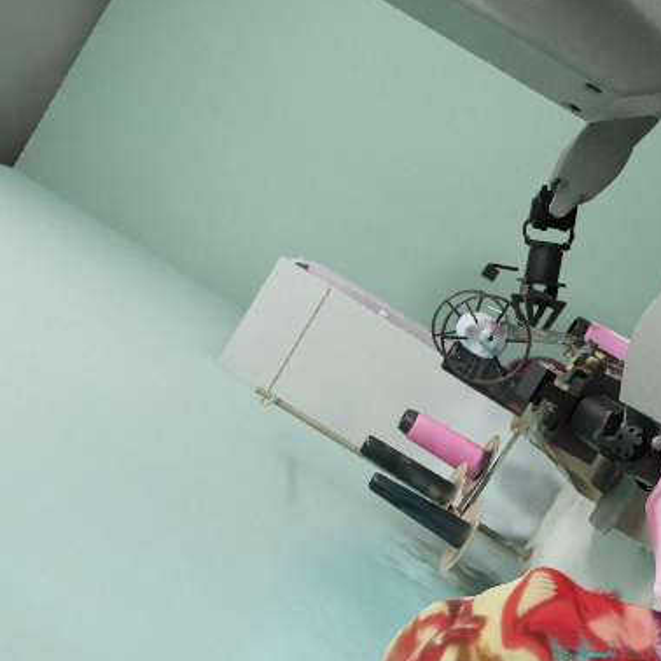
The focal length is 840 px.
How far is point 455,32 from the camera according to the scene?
1.21 meters

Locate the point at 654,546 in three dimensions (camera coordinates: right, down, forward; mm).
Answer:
(261, 173, 684)

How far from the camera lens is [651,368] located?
2.769ft

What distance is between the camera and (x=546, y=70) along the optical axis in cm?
114.8

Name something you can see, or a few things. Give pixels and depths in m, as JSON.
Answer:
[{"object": "beige thread holder", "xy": [476, 514], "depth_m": 1.331}, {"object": "black thread cone", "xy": [420, 478], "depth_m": 1.418}]

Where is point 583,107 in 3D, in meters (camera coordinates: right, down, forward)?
(0.365, -0.323, 1.204)

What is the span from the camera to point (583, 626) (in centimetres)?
70.3

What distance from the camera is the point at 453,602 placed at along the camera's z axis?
2.681ft

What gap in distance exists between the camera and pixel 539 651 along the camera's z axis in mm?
678

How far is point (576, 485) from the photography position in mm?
1149

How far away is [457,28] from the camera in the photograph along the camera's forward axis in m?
1.19
